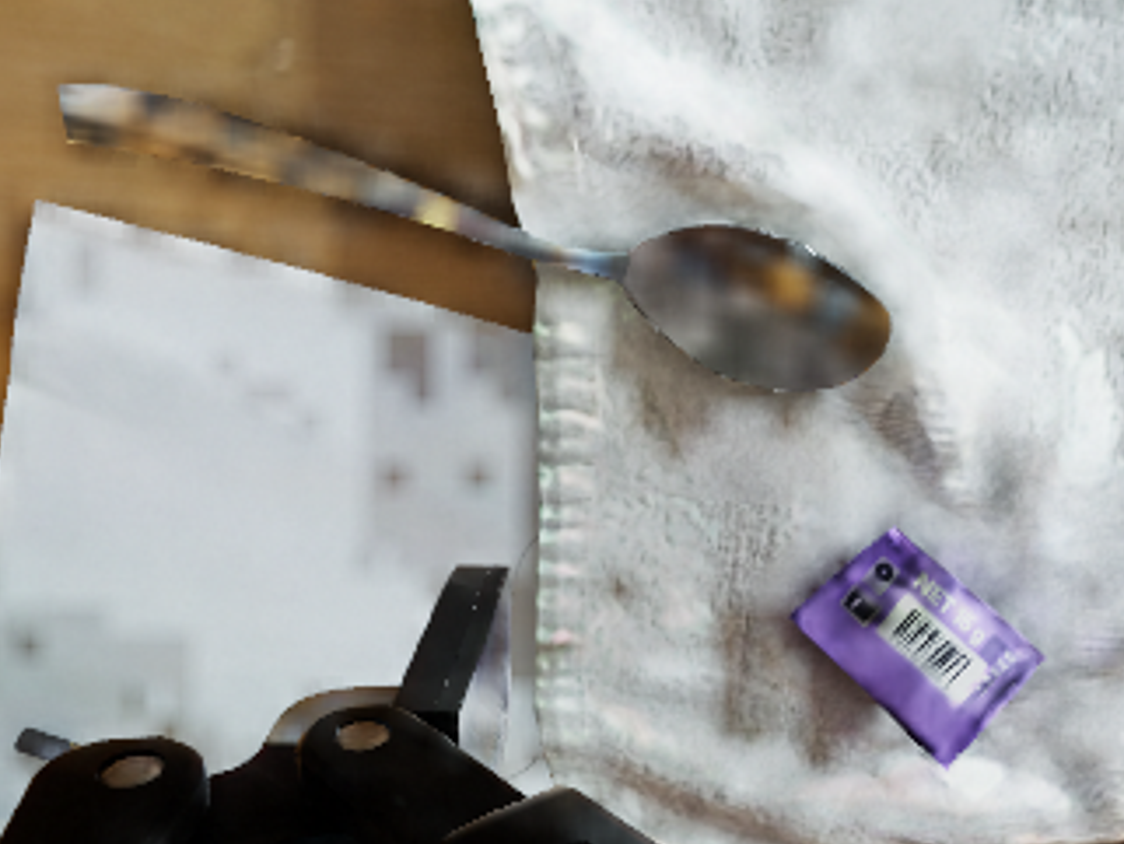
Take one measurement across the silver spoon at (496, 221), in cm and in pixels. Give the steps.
Physical span ~ 20.5 cm
Opposite edges: (84, 84), (885, 351)
Apparent span = sqrt((885 - 84)**2 + (351 - 84)**2) = 844 px
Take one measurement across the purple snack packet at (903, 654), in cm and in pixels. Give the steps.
Physical span ~ 4.2 cm
Opposite edges: (867, 692), (968, 588)
Apparent span = sqrt((968 - 867)**2 + (692 - 588)**2) = 145 px
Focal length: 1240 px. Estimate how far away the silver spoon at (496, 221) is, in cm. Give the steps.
Distance from the camera = focal length * physical span / apparent span = 1240 * 20.5 / 844 = 30.1 cm
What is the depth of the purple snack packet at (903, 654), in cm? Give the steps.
Distance from the camera = focal length * physical span / apparent span = 1240 * 4.2 / 145 = 35.9 cm
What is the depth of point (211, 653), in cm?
35.5
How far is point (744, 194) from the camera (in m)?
0.30
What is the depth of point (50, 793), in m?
0.10
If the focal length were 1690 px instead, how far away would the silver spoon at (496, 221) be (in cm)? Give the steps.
Distance from the camera = focal length * physical span / apparent span = 1690 * 20.5 / 844 = 41.0 cm
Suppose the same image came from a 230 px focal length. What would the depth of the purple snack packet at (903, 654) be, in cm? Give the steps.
Distance from the camera = focal length * physical span / apparent span = 230 * 4.2 / 145 = 6.7 cm
